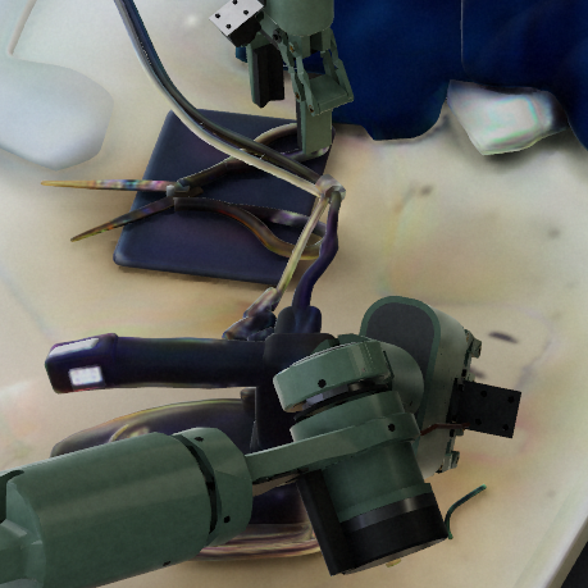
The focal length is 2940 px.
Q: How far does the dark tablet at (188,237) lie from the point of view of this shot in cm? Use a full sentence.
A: The camera sees the dark tablet at (188,237) at a depth of 212 centimeters.
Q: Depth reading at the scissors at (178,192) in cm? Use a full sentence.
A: The scissors at (178,192) lies at roughly 216 centimeters from the camera.
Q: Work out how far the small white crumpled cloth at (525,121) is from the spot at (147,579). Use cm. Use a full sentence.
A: A string stretched from the small white crumpled cloth at (525,121) to the spot at (147,579) would measure 55 centimeters.
